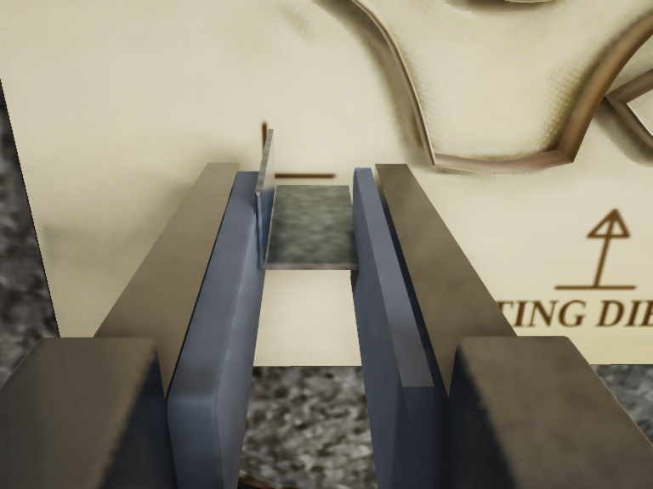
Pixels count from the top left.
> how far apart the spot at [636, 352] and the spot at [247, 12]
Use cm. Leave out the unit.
10
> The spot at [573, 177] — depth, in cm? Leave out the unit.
10
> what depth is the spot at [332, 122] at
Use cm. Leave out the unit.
9
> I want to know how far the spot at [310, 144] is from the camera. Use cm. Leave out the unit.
9
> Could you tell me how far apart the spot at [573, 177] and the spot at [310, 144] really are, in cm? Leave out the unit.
4
